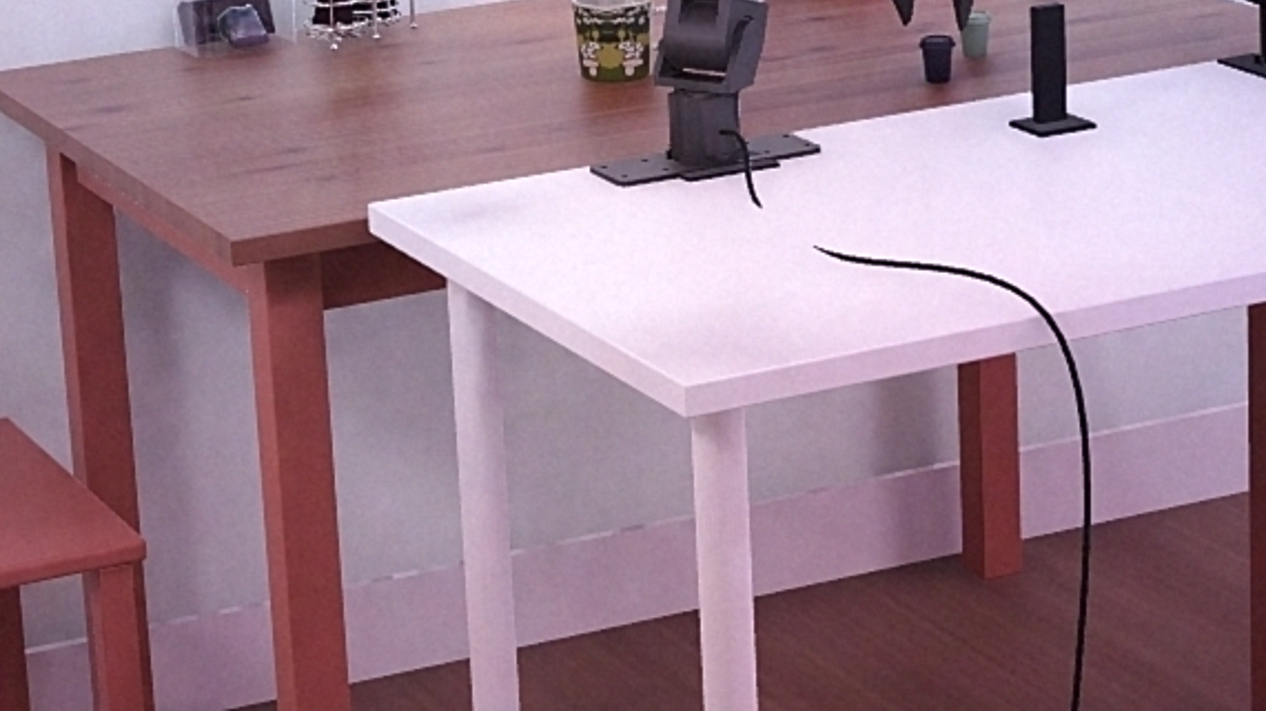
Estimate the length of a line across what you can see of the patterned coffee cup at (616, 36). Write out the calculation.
Real size ≈ 7.6 cm
Endpoints: (576, 36), (654, 36)
Size in the image = 654 − 576 = 78 px
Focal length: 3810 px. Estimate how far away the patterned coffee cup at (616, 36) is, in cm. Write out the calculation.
Depth = focal length × real size / size in the image = 3810 × 7.6 / 78 = 371.2 cm
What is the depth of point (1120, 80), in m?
3.567
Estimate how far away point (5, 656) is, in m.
3.764
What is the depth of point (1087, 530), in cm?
284.8
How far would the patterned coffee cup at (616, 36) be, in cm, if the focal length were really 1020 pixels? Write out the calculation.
Depth = focal length × real size / size in the image = 1020 × 7.6 / 78 = 99.4 cm
